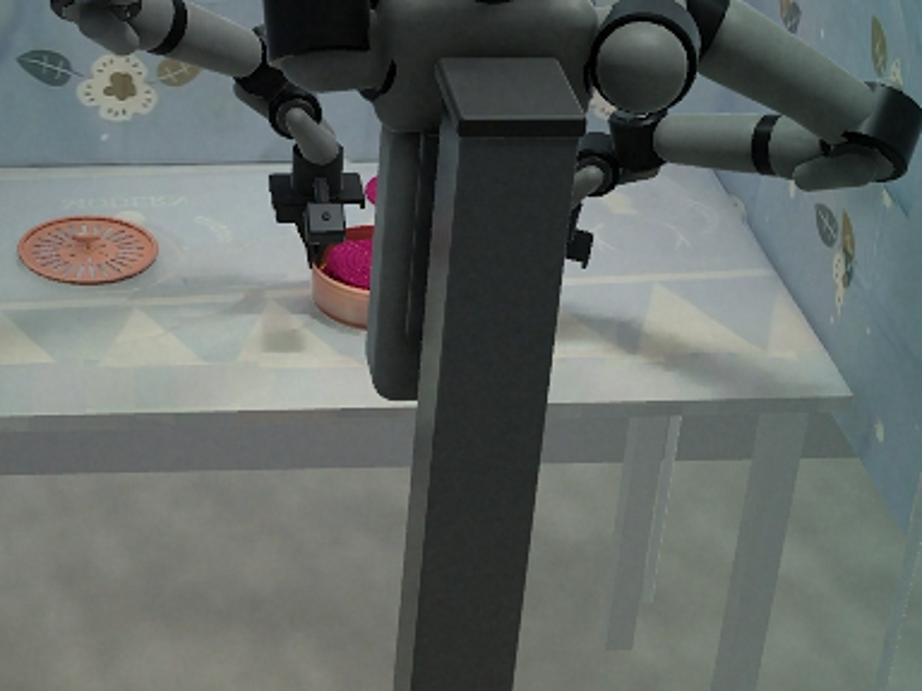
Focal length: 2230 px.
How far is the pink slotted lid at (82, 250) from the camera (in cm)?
259.6
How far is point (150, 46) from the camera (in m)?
2.231
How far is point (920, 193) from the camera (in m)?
2.234
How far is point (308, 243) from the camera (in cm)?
237.7
